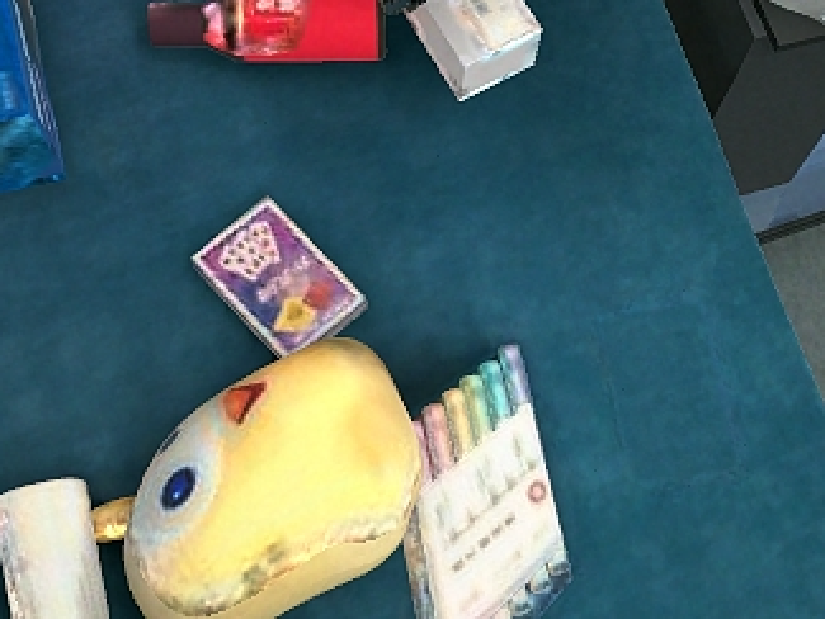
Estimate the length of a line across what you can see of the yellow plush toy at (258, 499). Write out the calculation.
Physical size ~ 16.5 cm
Endpoints: (126, 570), (410, 419)
Apparent size = sqrt((410 - 126)**2 + (570 - 419)**2) = 322 px
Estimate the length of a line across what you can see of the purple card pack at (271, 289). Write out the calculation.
Physical size ~ 6.2 cm
Endpoints: (241, 317), (317, 248)
Apparent size = sqrt((317 - 241)**2 + (317 - 248)**2) = 103 px
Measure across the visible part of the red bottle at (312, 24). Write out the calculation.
Physical size ~ 11.8 cm
Endpoints: (201, 24), (385, 24)
Apparent size = 385 - 201 = 184 px
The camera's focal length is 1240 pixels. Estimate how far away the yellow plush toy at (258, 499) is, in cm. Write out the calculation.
Distance from the camera = focal length * physical size / apparent size = 1240 * 16.5 / 322 = 63.5 cm
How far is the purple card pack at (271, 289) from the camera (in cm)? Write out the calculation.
Distance from the camera = focal length * physical size / apparent size = 1240 * 6.2 / 103 = 74.6 cm
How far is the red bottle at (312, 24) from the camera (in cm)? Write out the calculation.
Distance from the camera = focal length * physical size / apparent size = 1240 * 11.8 / 184 = 79.5 cm
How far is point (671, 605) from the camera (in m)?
0.73
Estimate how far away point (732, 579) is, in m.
0.74
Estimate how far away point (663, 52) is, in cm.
88.2
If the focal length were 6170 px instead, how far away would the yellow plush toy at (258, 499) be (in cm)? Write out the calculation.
Distance from the camera = focal length * physical size / apparent size = 6170 * 16.5 / 322 = 316.2 cm
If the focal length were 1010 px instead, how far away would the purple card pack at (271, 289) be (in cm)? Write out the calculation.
Distance from the camera = focal length * physical size / apparent size = 1010 * 6.2 / 103 = 60.8 cm
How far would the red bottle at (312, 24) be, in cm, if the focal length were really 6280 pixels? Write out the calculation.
Distance from the camera = focal length * physical size / apparent size = 6280 * 11.8 / 184 = 402.7 cm
